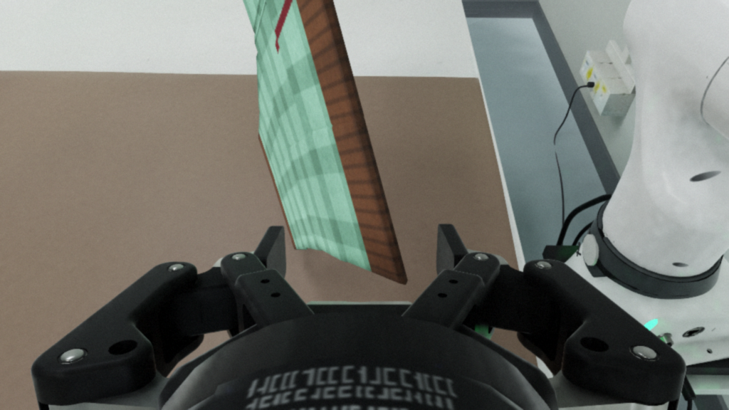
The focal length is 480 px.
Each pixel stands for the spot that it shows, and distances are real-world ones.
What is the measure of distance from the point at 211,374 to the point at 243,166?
1.908ft

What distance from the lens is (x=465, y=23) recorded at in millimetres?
887

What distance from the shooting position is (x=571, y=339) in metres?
0.110

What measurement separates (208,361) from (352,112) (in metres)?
0.139

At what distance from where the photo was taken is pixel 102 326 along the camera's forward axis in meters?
0.117

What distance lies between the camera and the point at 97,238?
0.550 metres

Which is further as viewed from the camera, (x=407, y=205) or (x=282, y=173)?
(x=407, y=205)

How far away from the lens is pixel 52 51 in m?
0.829

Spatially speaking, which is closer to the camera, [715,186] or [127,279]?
[715,186]

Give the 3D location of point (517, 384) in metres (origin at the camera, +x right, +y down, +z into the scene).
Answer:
(0.022, 0.026, 0.070)

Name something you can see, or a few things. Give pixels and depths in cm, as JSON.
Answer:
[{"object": "folded checked cloth", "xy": [302, 128], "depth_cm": 26.9}]

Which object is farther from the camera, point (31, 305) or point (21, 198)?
point (21, 198)

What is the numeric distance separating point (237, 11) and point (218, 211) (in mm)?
518

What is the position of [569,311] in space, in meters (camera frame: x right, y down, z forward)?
(0.055, 0.028, 0.129)

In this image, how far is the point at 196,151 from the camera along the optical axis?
64.9cm

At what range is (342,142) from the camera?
220 millimetres

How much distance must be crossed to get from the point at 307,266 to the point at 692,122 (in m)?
0.377

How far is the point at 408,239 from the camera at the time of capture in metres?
0.546
